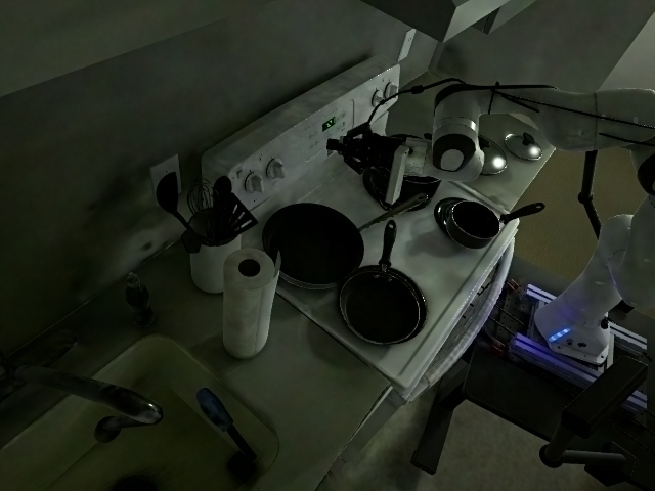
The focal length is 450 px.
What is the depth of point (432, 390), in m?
2.03
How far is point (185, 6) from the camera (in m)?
0.38
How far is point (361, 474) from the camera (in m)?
1.76
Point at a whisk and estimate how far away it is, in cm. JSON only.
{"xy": [207, 232], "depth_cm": 102.2}
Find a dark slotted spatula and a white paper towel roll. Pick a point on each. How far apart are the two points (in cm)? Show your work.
Dark slotted spatula: at (247, 216), depth ≈ 90.0 cm
White paper towel roll: at (253, 277), depth ≈ 80.1 cm
Difference across the image ≈ 11.9 cm
Depth difference = 90.0 - 80.1 = 9.9 cm
Total distance = √(difference across the image² + depth difference²) = √(11.9² + 9.9²) = 15.5 cm
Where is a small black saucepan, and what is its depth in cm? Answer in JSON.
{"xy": [471, 223], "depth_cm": 139.6}
